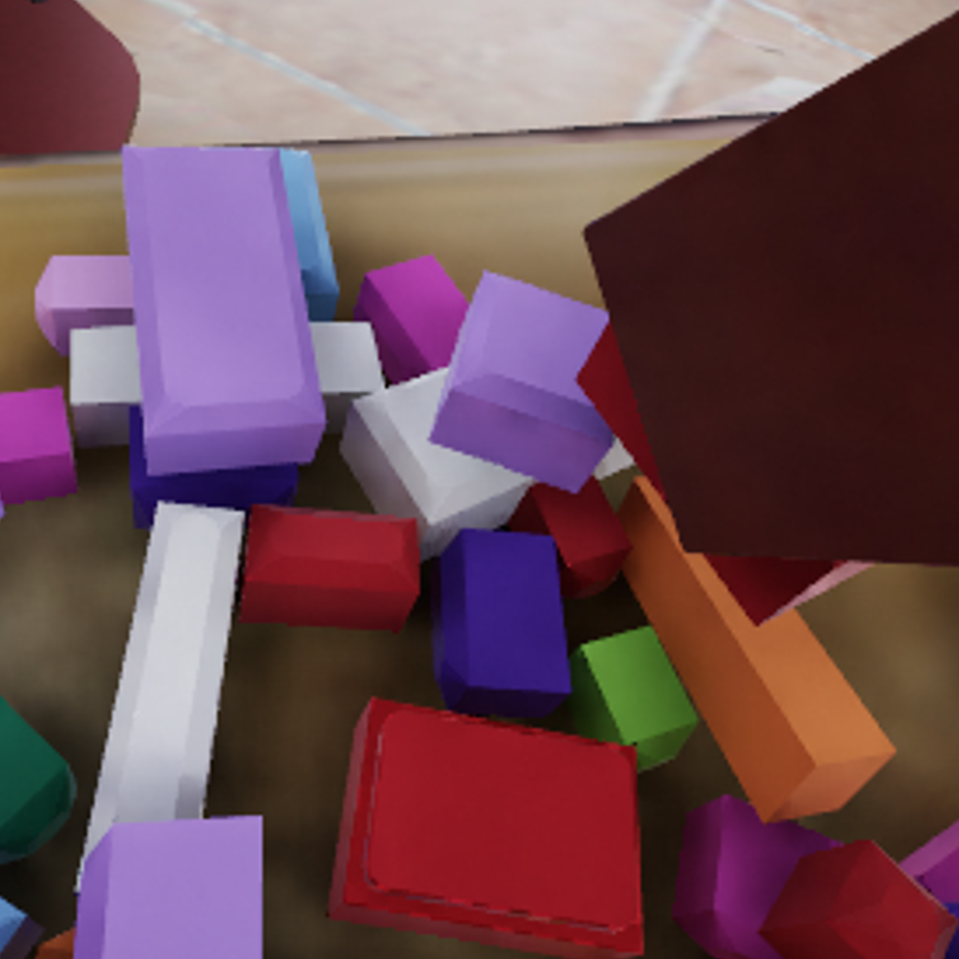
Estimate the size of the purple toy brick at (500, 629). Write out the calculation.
Actual span ≈ 1.8 cm
Opposite edges: (500, 532), (500, 716)
Span in pixels = 716 − 532 = 184 px
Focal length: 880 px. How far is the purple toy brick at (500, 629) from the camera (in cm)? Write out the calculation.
Distance from the camera = focal length × actual span ÷ span in pixels = 880 × 1.8 ÷ 184 = 8.6 cm
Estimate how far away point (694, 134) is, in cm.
18.2
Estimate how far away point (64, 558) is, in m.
0.09
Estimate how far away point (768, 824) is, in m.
0.08
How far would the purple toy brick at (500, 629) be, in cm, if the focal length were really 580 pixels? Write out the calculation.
Distance from the camera = focal length × actual span ÷ span in pixels = 580 × 1.8 ÷ 184 = 5.7 cm
